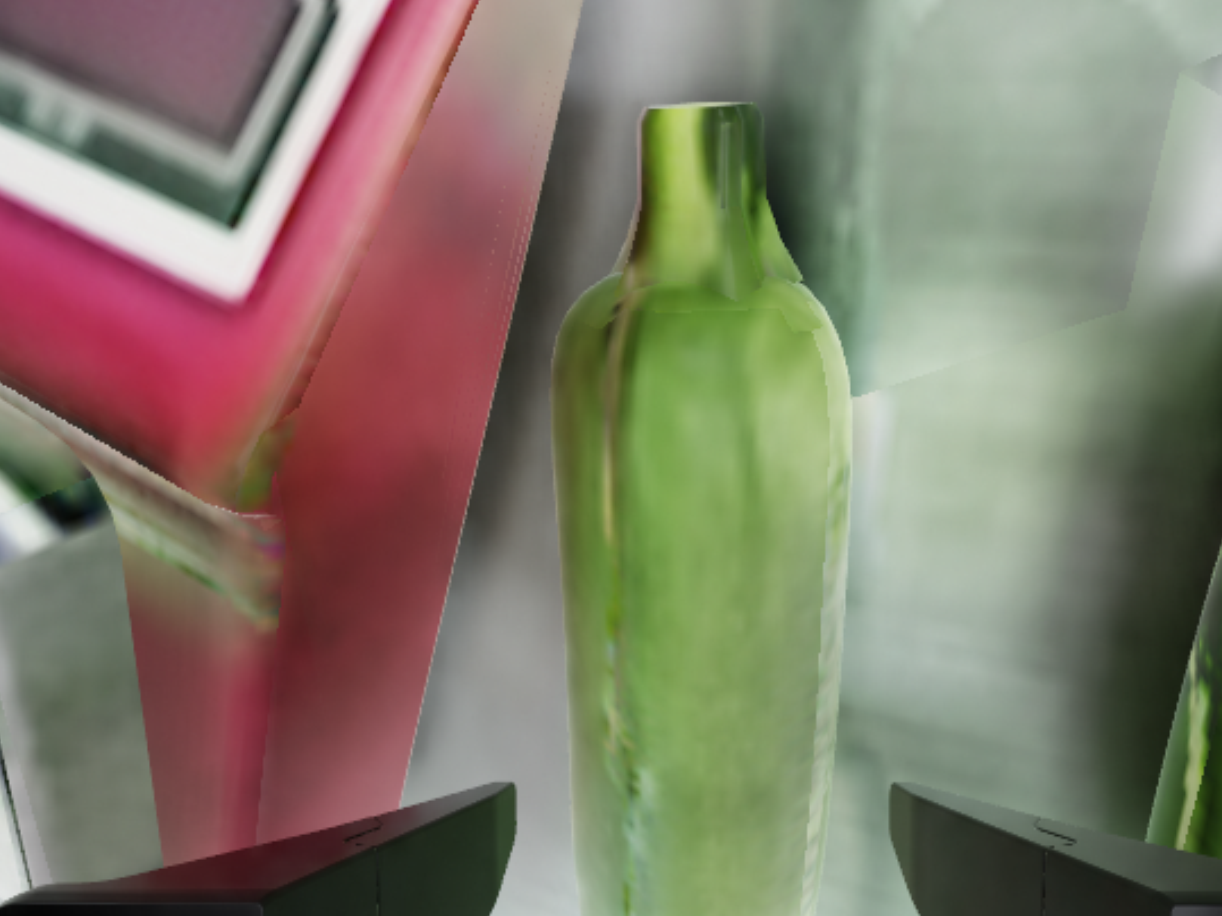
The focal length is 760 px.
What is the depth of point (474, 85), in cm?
9.7
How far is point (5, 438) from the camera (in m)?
0.08
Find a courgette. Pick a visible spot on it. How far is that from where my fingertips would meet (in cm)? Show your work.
Where the fingertips would meet: at (702, 802), depth ≈ 14.1 cm
Courgette: at (753, 561), depth ≈ 12.2 cm
Forward = object depth - fingertip depth = 12.2 - 14.1 = -1.9 cm
Right of the fingertips ≈ 0.8 cm
Down from the fingertips ≈ -4.8 cm
Distance = √(forward² + right² + down²) = √((-1.9)² + 0.8² + (-4.8)²) = 5.2 cm
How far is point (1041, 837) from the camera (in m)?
0.10
